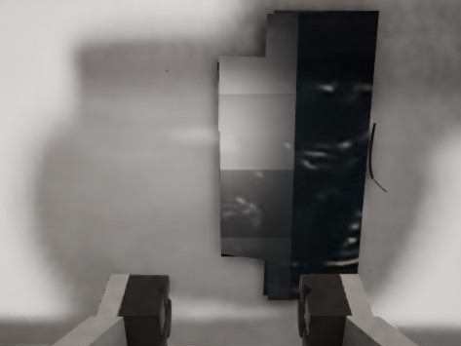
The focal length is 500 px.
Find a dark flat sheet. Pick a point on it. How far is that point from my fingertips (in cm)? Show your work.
Where the fingertips would meet: at (234, 290), depth ≈ 13.3 cm
Dark flat sheet: at (319, 112), depth ≈ 24.5 cm
Forward = object depth - fingertip depth = 24.5 - 13.3 = 11.2 cm
Right of the fingertips ≈ 4.2 cm
Down from the fingertips ≈ -6.2 cm
Total distance = √(forward² + right² + down²) = √(11.2² + 4.2² + (-6.2)²) = 13.5 cm
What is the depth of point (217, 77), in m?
0.246
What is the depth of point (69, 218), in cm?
26.9
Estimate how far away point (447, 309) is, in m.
0.287
